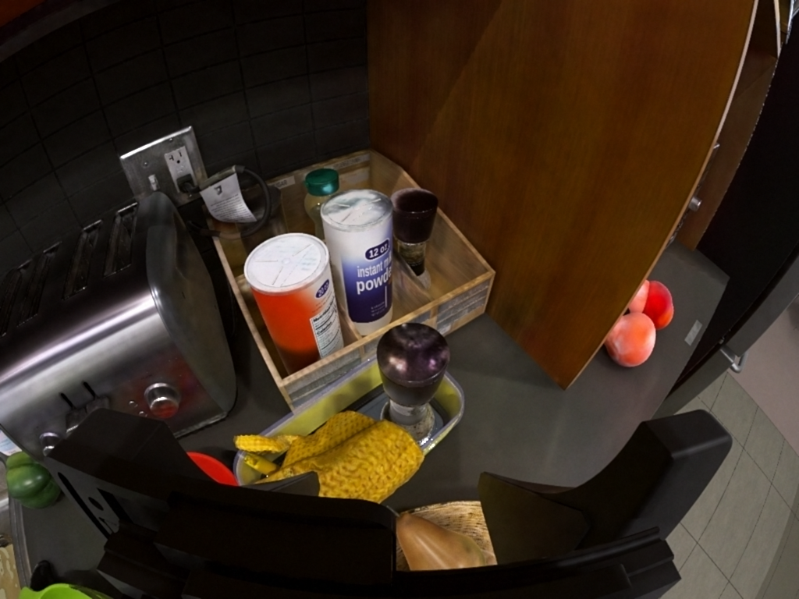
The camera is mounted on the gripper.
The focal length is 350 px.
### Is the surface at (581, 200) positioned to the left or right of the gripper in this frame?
Right

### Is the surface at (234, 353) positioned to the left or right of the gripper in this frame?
Left

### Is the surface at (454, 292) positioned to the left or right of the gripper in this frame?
Right

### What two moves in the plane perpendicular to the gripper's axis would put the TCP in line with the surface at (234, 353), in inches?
Left by 9.0 in, down by 4.2 in

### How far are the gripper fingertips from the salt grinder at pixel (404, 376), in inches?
4.8 in

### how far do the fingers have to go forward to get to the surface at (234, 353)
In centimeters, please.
28.9 cm

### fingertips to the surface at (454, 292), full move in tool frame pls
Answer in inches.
Right by 2.7 in, down by 0.6 in, forward by 11.3 in

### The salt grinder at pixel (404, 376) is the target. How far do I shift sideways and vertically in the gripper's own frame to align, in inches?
Right by 0.2 in, down by 0.8 in

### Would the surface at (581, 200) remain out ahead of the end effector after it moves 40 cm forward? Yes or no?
No

